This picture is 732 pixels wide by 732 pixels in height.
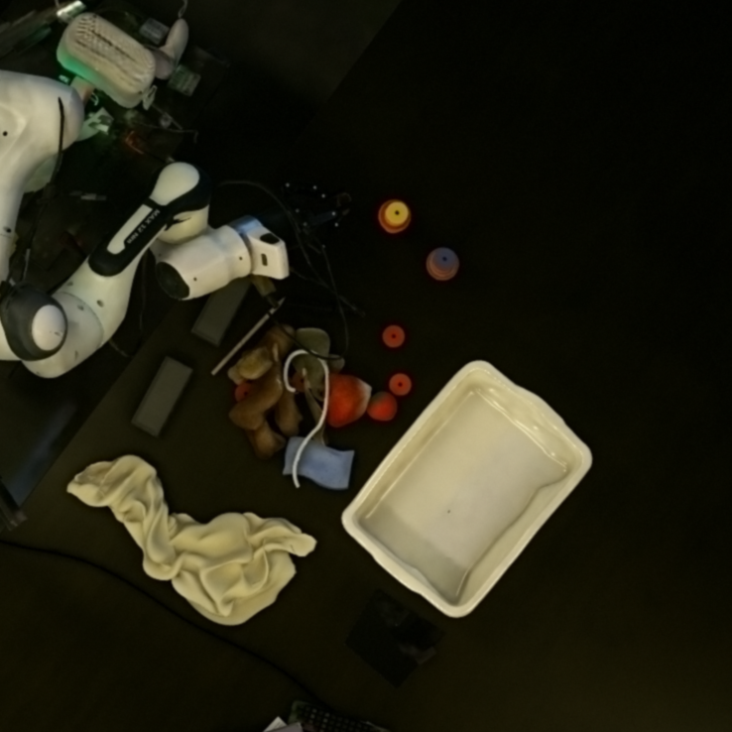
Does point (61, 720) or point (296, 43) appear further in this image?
point (296, 43)

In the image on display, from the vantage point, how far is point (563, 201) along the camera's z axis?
4.542 metres

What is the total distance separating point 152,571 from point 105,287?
52.0 centimetres

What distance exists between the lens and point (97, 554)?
443.9cm

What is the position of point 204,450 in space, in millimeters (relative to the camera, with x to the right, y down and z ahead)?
(-267, 141, 4467)

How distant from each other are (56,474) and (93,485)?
0.241ft

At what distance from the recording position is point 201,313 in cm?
446.5

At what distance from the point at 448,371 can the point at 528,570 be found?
35.7 centimetres

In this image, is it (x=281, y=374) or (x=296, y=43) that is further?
(x=296, y=43)

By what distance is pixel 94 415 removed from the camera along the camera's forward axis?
4468 millimetres

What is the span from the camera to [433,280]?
4517mm

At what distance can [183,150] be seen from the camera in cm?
527.2

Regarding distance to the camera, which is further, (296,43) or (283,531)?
(296,43)

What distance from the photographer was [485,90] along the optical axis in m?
4.561

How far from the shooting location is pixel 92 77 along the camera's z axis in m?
4.254

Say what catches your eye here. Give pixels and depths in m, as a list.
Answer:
- grey block [169, 383]: 4.449 m
- white towel [210, 554]: 4.419 m
- black flat sheet [374, 646]: 4.434 m
- white plastic container [463, 537]: 4.460 m

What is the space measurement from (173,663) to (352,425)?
0.492 meters

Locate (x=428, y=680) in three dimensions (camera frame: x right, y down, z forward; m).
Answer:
(0.104, 0.518, 4.432)
